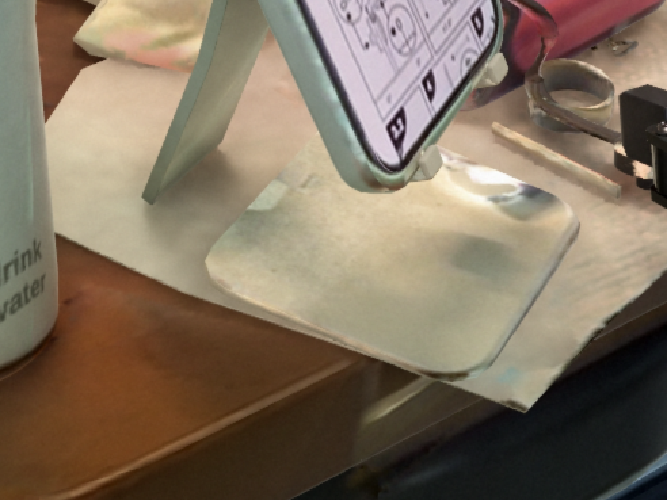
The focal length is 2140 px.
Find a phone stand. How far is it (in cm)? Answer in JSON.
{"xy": [328, 248], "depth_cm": 54.8}
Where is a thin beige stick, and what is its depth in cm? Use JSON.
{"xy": [504, 134], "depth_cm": 58.5}
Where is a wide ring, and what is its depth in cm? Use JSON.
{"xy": [568, 69], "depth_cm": 60.2}
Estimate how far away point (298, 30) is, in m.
0.474
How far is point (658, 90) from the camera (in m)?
0.529
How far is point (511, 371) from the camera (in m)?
0.512
